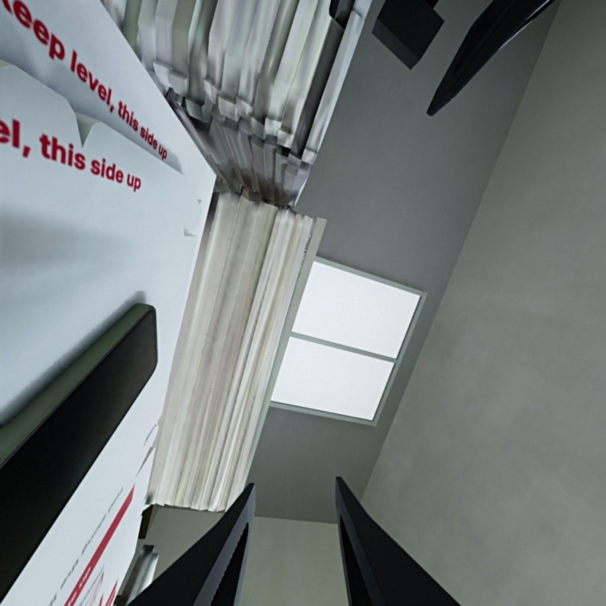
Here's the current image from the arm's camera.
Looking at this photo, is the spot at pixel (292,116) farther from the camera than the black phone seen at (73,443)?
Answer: Yes
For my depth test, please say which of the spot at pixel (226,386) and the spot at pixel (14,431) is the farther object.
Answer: The spot at pixel (226,386)
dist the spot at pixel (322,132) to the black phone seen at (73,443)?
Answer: About 35.1 cm
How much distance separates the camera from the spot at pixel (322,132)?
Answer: About 27.0 cm
